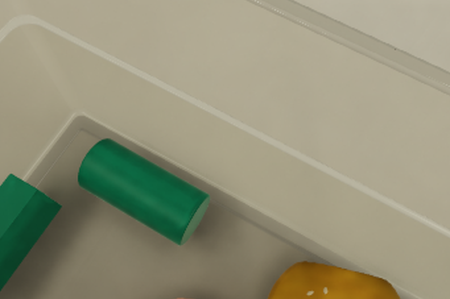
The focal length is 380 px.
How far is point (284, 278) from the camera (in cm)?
18.5
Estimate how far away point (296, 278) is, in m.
0.18
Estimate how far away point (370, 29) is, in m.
0.25
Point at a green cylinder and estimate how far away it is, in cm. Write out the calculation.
Pixel: (169, 206)
Edge pixels: (85, 155), (198, 223)
Size in the image = √((198 − 85)² + (223 − 155)²) = 132 px
Actual size ≈ 6.3 cm
Distance = focal length × actual size ÷ size in the image = 380 × 6.3 ÷ 132 = 18.1 cm
